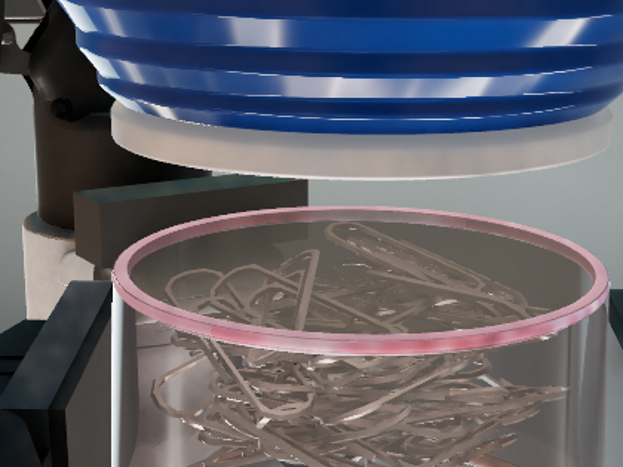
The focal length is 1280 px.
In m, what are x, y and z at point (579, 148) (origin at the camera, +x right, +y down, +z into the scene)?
(0.026, -0.008, 0.125)

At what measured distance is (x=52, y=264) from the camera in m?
0.54

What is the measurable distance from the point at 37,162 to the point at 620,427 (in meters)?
0.44

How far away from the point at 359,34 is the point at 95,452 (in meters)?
0.05

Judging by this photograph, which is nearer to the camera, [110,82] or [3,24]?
[110,82]

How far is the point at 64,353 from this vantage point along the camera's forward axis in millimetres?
133

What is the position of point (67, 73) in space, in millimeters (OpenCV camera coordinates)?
(-99, -65, 532)

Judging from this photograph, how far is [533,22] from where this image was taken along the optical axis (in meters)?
0.11

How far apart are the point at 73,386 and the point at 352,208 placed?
0.187 feet

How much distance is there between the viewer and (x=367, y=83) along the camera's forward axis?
0.11 meters

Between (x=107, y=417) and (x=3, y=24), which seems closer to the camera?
(x=107, y=417)

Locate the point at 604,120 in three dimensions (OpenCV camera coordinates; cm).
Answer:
(3.0, -1.2, 13.1)

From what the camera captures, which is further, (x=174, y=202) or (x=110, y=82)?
(x=174, y=202)

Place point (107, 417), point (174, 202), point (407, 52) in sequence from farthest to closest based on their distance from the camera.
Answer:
point (174, 202)
point (107, 417)
point (407, 52)

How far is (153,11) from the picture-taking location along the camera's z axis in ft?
0.38

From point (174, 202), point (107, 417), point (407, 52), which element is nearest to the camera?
point (407, 52)

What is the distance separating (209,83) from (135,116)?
0.050 feet

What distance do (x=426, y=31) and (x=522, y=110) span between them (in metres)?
0.01

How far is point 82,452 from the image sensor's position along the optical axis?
0.13 m

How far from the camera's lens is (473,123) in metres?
0.12

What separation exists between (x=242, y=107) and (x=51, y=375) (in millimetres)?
34

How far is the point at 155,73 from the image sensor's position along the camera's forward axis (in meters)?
0.12

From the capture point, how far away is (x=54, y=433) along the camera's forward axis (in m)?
0.12
